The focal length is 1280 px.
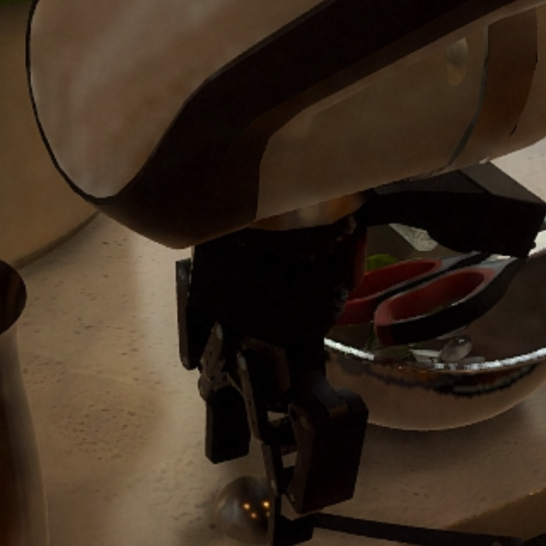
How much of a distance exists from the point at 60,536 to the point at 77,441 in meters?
0.073

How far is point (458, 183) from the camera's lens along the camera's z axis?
1.743 ft

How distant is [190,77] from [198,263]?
8.56 inches

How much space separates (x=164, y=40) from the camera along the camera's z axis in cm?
32.3

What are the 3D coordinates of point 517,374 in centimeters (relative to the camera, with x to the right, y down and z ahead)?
(12.1, 5.0, 64.0)

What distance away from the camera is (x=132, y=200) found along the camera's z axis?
356 mm

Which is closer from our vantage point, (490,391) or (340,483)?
(340,483)

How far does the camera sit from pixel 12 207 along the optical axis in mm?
778

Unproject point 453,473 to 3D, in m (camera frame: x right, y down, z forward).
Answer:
(0.094, 0.105, 0.672)

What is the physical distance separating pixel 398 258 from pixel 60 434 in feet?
0.787

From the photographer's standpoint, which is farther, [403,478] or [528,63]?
[403,478]

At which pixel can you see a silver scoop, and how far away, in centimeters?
[466,540], 62.5 centimeters

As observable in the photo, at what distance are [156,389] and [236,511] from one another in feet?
0.401

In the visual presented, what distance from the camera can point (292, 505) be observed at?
557 mm

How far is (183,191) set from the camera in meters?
0.345

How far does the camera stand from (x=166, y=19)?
1.055 feet

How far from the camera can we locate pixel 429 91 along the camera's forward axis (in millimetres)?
370

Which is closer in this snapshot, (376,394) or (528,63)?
(528,63)
